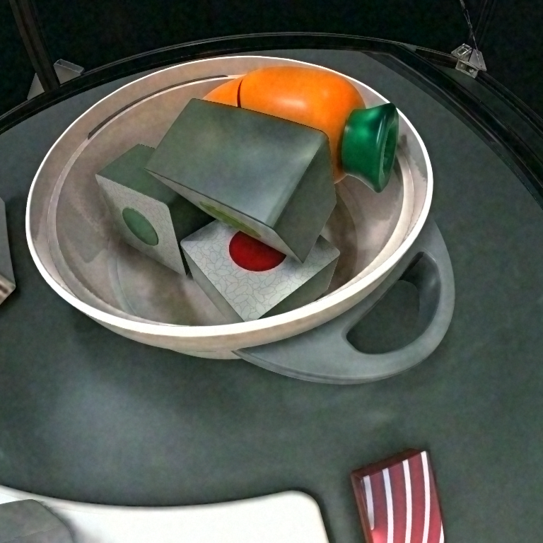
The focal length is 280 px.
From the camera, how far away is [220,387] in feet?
0.294

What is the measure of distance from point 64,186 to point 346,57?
0.320 meters

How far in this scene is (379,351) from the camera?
0.096 m

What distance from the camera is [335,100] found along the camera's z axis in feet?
0.204

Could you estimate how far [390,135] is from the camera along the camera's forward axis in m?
0.070

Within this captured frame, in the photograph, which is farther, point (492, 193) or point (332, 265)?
point (492, 193)

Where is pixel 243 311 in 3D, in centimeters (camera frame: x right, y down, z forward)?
(-0.7, 1.1, 7.3)

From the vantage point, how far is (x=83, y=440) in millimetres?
75

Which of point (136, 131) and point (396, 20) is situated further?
point (396, 20)

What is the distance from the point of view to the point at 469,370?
0.299 feet

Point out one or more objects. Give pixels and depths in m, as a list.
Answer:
- red striped flat block (392,512): 0.057 m
- green sushi roll (206,155): 0.053 m

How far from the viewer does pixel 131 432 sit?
0.261 ft

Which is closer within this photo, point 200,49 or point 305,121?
point 305,121

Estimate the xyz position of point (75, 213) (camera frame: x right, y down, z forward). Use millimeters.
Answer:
(-67, -20, 77)

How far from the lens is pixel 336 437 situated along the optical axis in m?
0.082

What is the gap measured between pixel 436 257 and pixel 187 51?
1.034 feet

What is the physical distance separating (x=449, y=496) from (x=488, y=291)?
0.096 meters

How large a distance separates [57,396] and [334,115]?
0.459 feet
